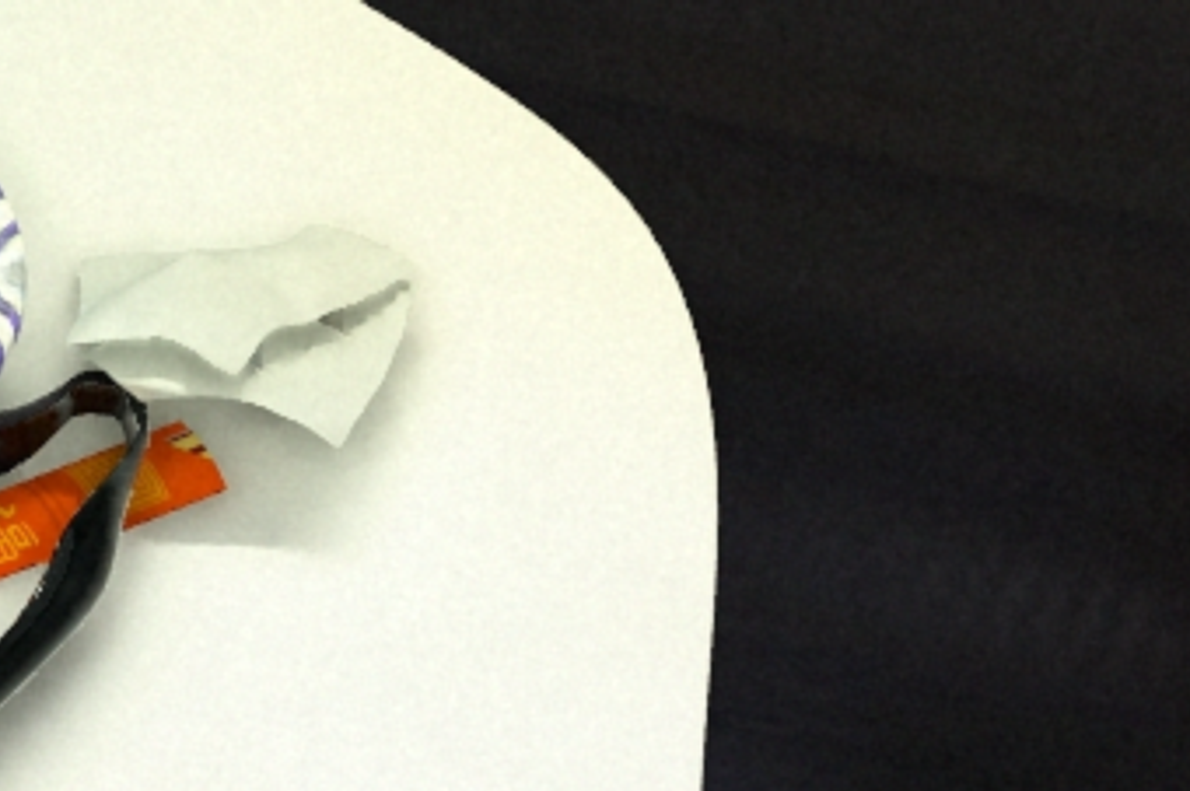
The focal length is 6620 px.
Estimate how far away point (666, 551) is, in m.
1.835
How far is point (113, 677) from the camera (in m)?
1.767
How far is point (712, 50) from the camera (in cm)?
303.9
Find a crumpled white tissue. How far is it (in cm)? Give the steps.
Location: (260, 341)
Edges: (81, 277), (394, 350)
Size in pixels = sqrt((394 - 81)^2 + (350 - 277)^2) = 321 px
Physical size: about 8.9 cm
Depth = focal length * physical size / size in pixels = 6620 * 8.9 / 321 = 183.5 cm
